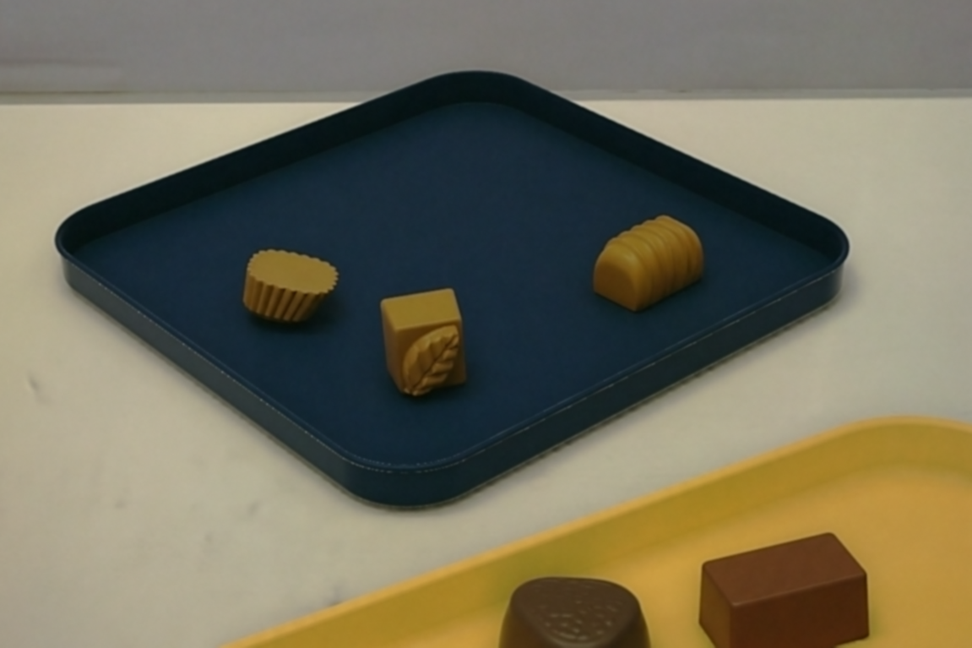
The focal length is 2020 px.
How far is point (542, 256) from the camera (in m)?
0.634
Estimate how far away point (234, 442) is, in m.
0.555
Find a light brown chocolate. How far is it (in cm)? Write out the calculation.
Position in the image: (291, 291)
Opposite edges: (246, 278), (326, 296)
Size in the image = √((326 - 246)² + (296 - 278)²) = 82 px
Physical size ≈ 2.4 cm
Distance = focal length · physical size / size in the image = 2020 · 2.4 / 82 = 59.1 cm
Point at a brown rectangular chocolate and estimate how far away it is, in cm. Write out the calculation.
Position in the image: (775, 585)
Opposite edges: (700, 595), (867, 588)
Size in the image = √((867 - 700)² + (595 - 588)²) = 167 px
Physical size ≈ 3.8 cm
Distance = focal length · physical size / size in the image = 2020 · 3.8 / 167 = 46.0 cm
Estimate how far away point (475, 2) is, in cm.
77.3
